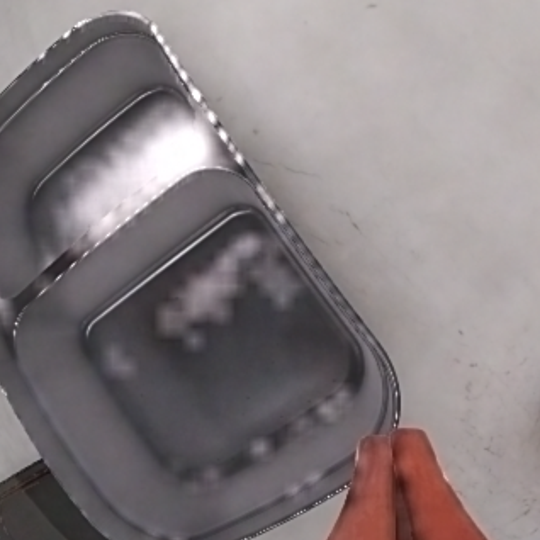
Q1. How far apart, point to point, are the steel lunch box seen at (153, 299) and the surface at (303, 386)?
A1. 8 cm

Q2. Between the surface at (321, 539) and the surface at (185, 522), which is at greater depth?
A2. the surface at (321, 539)

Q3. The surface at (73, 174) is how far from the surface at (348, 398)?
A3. 19 cm

